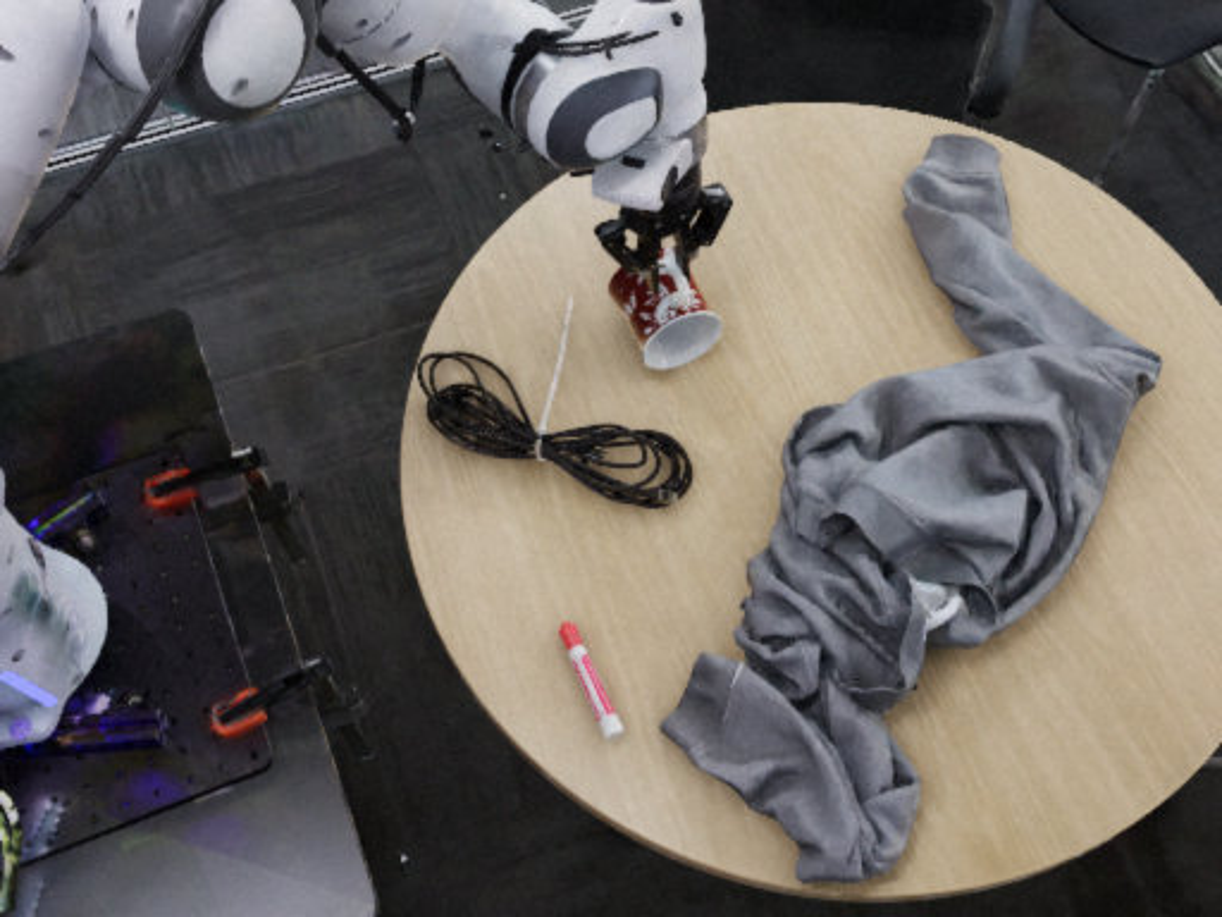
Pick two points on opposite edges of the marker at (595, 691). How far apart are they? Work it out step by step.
True size ≈ 9.3 cm
Edge pixels: (575, 647), (616, 737)
Size in the image = √((616 - 575)² + (737 - 647)²) = 99 px
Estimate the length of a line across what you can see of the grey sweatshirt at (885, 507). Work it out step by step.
True size ≈ 28.7 cm
Edge pixels: (780, 459), (1054, 585)
Size in the image = √((1054 - 780)² + (585 - 459)²) = 302 px
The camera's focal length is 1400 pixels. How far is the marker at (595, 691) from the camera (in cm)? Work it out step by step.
Depth = focal length × true size / size in the image = 1400 × 9.3 / 99 = 131.5 cm
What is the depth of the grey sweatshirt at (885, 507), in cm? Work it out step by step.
Depth = focal length × true size / size in the image = 1400 × 28.7 / 302 = 133.0 cm
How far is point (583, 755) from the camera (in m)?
1.305
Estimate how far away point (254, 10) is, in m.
0.775
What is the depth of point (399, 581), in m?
2.191
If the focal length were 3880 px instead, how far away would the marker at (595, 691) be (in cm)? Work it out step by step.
Depth = focal length × true size / size in the image = 3880 × 9.3 / 99 = 364.5 cm
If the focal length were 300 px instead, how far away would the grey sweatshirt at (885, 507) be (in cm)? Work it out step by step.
Depth = focal length × true size / size in the image = 300 × 28.7 / 302 = 28.5 cm
